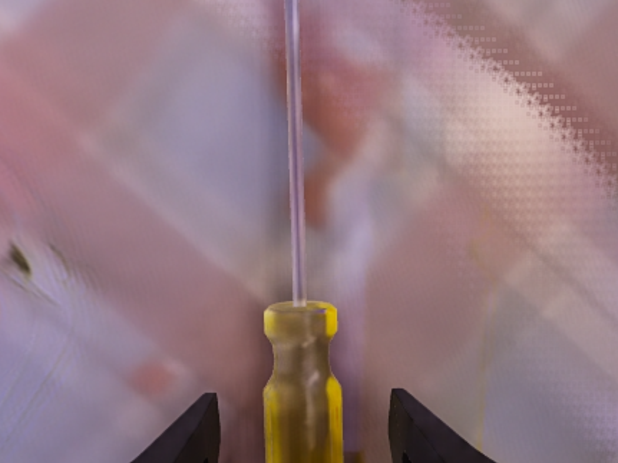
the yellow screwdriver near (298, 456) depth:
4 inches
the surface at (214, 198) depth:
5 inches
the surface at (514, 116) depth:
5 inches
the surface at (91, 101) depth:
5 inches
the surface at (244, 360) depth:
5 inches
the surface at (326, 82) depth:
5 inches
